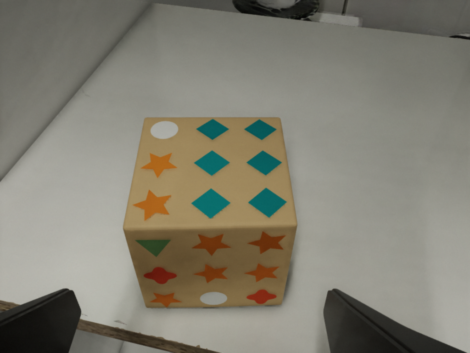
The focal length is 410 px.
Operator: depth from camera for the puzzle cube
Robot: 14.2 centimeters.
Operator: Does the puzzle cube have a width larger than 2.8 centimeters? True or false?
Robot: True.
